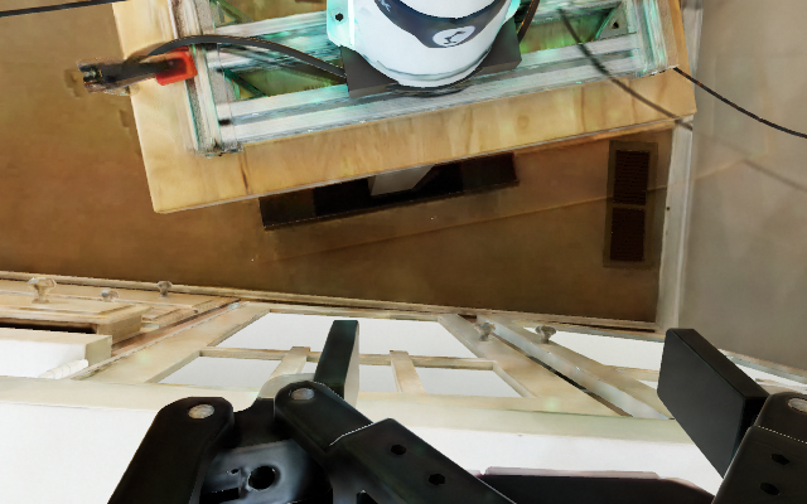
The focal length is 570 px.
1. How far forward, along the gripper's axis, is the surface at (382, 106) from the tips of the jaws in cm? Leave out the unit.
43.0
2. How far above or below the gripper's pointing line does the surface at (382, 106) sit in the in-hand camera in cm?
5.1 up
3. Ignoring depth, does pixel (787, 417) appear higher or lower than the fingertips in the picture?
lower
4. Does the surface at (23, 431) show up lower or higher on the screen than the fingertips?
lower
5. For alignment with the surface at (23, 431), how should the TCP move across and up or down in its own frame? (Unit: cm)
27.5 to the left, then 14.1 down
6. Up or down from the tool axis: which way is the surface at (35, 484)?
down
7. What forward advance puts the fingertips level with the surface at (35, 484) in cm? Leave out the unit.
14.7
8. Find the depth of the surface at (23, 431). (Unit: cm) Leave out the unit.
36.4
